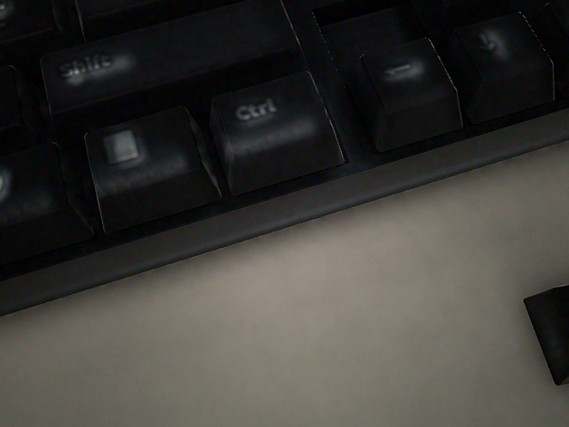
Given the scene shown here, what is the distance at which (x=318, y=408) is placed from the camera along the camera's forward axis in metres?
0.132

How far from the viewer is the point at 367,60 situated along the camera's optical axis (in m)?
0.136

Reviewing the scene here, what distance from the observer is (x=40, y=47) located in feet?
0.465

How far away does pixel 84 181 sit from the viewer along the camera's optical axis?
0.472 feet

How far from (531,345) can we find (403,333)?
0.024m

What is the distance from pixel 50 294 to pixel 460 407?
0.265 feet

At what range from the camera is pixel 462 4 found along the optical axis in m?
0.141

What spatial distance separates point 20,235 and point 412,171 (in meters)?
0.075

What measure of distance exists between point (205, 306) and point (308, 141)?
0.039 meters

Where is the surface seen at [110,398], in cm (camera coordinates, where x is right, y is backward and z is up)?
(-3.2, -13.4, -3.5)

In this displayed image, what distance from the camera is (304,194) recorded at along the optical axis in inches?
5.41

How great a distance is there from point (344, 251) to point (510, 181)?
3.9 centimetres

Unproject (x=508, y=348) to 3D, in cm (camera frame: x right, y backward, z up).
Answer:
(4.2, -13.5, -2.6)

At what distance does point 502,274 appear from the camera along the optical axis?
0.466 ft

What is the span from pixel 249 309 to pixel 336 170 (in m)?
0.032

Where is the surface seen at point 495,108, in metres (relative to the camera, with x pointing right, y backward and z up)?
(0.040, -0.137, 0.020)

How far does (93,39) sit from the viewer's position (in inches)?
5.66

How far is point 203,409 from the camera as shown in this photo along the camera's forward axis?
0.133 metres
